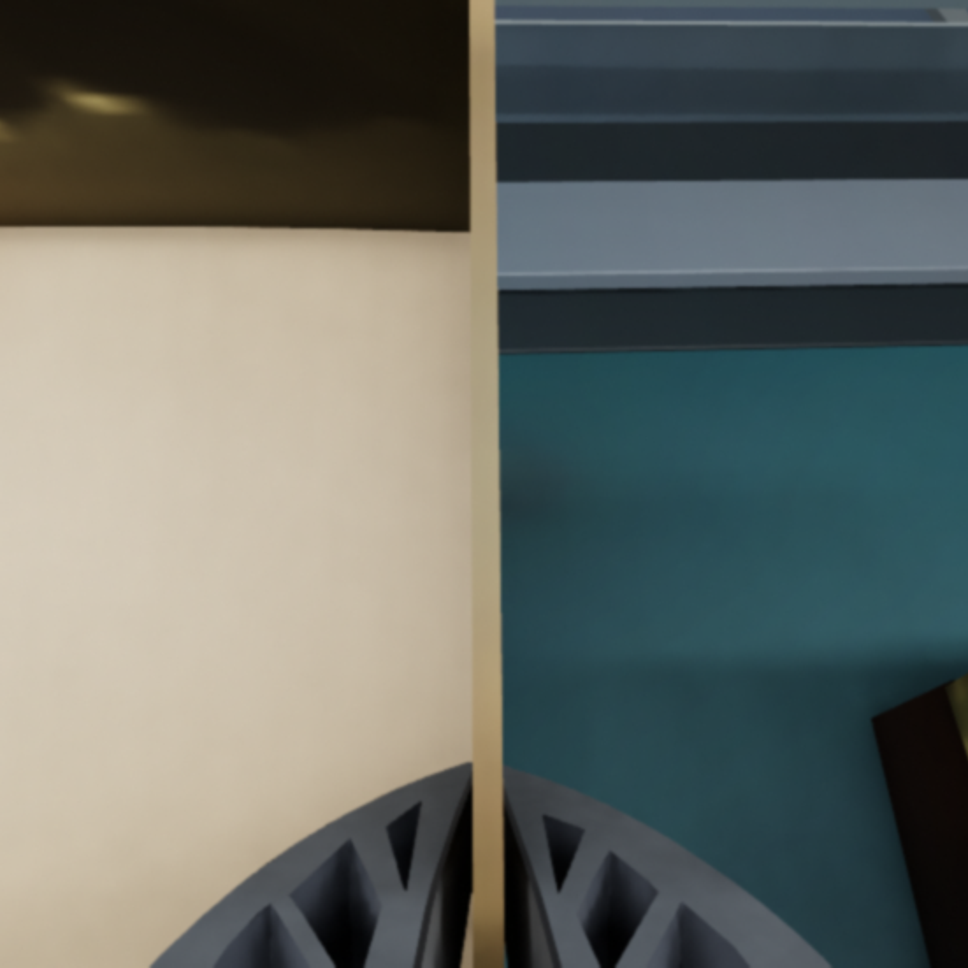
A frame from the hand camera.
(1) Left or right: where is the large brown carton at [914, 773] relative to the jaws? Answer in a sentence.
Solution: Compared with the jaws, the large brown carton at [914, 773] is off to the right.
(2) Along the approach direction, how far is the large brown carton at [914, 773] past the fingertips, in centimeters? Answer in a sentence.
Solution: Moving straight along its axis, the tool tip reaches the level of the large brown carton at [914, 773] after 24.7 cm.
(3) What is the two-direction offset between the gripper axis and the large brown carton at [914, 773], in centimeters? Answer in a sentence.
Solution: In the gripper's own frame, pointing the fingers straight at the large brown carton at [914, 773] calls for a shift of 20.0 cm to the right and 13.1 cm down.
